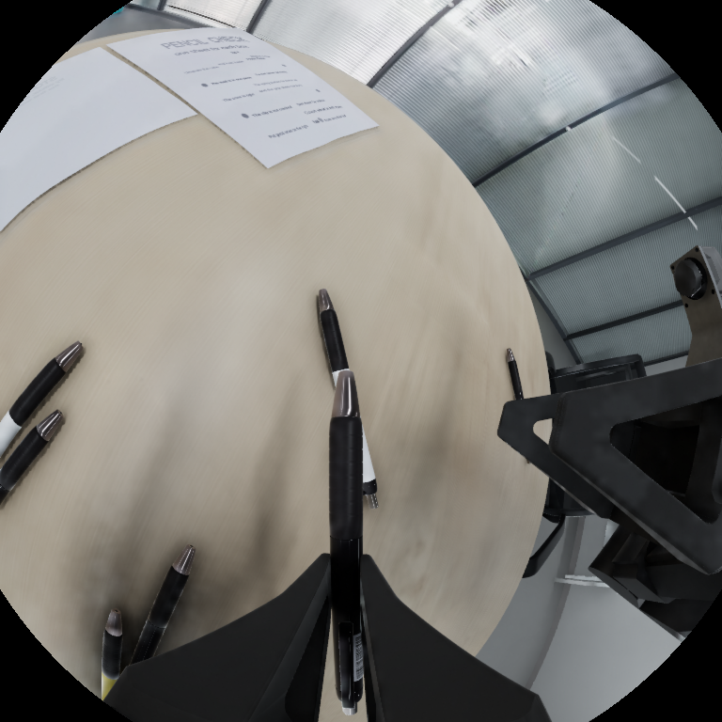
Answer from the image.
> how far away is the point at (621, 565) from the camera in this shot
~6.9 inches
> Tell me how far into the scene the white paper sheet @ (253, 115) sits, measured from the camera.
~7.3 inches
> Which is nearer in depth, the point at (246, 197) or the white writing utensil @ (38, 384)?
the white writing utensil @ (38, 384)
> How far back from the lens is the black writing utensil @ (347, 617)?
~2.7 inches
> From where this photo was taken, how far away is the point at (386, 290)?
~8.9 inches
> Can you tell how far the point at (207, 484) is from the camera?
~4.9 inches
